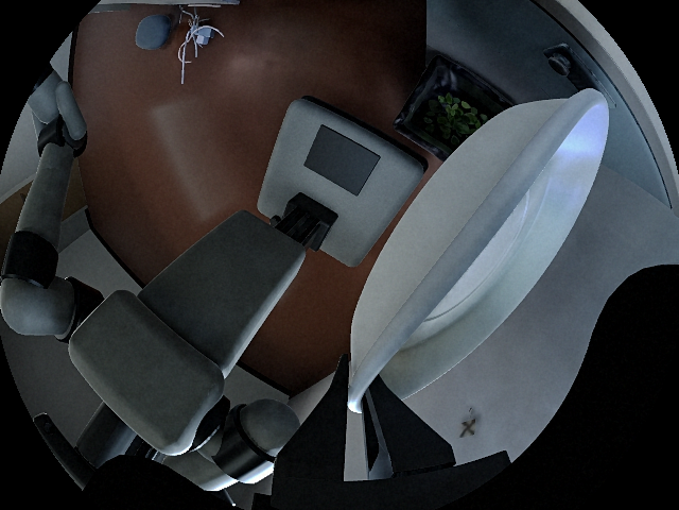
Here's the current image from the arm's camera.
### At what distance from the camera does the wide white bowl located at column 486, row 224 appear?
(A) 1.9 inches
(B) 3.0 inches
A

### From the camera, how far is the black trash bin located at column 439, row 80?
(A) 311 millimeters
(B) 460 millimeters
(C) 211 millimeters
B

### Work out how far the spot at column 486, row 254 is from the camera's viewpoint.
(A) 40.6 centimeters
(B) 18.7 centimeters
B

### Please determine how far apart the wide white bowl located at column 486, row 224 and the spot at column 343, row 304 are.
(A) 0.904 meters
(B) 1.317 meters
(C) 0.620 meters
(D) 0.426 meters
B

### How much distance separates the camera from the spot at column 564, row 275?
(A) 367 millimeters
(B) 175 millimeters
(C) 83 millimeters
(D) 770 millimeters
A

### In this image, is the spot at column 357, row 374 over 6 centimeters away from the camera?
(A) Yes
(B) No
A

